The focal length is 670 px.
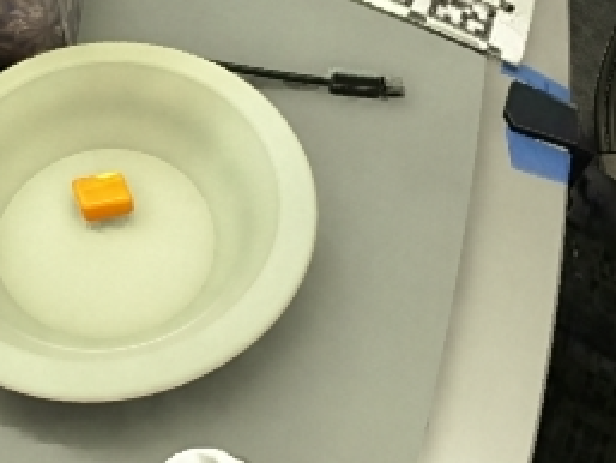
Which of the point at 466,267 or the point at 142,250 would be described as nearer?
the point at 142,250

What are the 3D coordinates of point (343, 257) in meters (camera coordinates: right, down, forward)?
(0.015, 0.011, 0.274)

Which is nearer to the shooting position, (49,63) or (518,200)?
(49,63)

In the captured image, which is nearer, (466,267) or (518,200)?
(466,267)

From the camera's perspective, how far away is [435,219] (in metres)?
0.292

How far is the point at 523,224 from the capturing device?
12.31 inches

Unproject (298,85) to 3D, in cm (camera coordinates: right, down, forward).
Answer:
(-0.3, -7.1, 31.8)

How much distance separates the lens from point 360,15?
0.352 metres

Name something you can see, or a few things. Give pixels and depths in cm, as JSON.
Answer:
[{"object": "beige bowl", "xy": [15, 269], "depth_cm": 24.3}, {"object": "small orange block", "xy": [97, 200], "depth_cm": 25.2}]

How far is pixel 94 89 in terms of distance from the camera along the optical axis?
266 millimetres

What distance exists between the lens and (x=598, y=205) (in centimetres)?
74.8

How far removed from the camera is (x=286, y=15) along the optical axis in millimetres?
343

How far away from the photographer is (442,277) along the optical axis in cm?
27.8

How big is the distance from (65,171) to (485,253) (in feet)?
0.622

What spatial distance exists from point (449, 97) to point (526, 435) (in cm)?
16.7

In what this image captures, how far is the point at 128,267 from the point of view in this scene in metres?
0.254

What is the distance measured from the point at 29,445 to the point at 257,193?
12.6 cm

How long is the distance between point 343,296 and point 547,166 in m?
0.145
